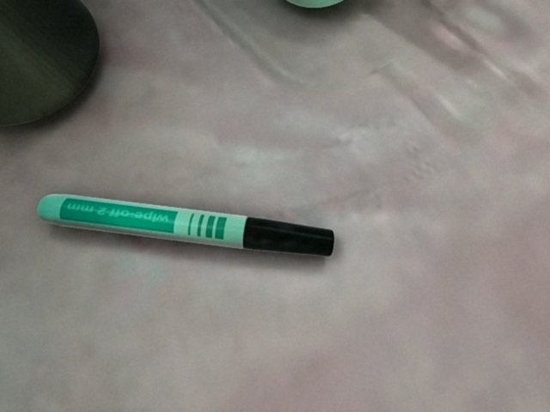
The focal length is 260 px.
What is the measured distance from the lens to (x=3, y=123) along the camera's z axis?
0.468ft

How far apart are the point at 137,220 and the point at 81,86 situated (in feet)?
0.309

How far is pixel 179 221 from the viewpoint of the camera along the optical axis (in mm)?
123

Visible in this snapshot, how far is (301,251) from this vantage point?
123 mm

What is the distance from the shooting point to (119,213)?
12.4 centimetres

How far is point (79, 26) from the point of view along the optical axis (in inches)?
5.66

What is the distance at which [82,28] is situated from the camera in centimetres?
14.5

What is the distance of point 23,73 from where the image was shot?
0.128 metres

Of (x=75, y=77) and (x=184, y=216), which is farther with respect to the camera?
(x=75, y=77)

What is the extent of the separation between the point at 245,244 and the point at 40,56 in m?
0.138

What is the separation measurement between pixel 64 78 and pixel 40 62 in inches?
0.46

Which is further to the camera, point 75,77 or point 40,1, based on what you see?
point 75,77

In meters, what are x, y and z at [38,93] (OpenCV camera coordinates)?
(-0.125, -0.059, 0.137)

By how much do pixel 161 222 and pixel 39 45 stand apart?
10.6cm

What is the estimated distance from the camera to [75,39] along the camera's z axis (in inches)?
5.55

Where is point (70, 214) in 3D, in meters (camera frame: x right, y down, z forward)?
(-0.098, 0.004, 0.124)

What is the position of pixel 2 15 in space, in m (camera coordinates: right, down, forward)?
(-0.118, -0.083, 0.112)

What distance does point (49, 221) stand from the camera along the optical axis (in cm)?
12.8
